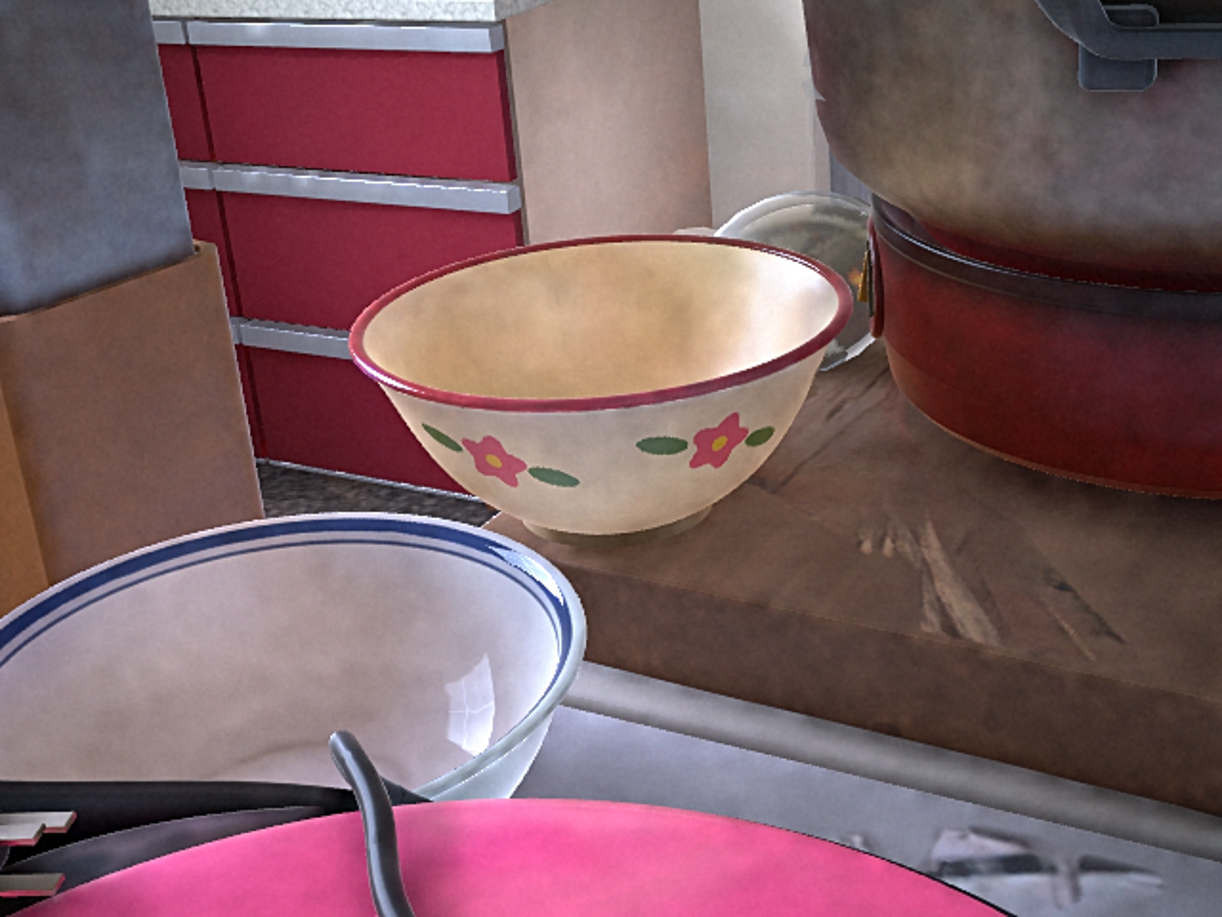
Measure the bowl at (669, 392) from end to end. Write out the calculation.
Actual span ≈ 14.7 cm
Opposite edges: (391, 402), (813, 381)
Span in the image = √((813 − 391)² + (402 − 381)²) = 423 px
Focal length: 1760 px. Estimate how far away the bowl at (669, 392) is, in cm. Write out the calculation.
Distance = focal length × actual span ÷ span in the image = 1760 × 14.7 ÷ 423 = 61.2 cm
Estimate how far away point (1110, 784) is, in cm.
55.3
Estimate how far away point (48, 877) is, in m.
0.368
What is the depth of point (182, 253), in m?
0.938
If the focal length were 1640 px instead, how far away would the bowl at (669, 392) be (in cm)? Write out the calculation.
Distance = focal length × actual span ÷ span in the image = 1640 × 14.7 ÷ 423 = 57.0 cm
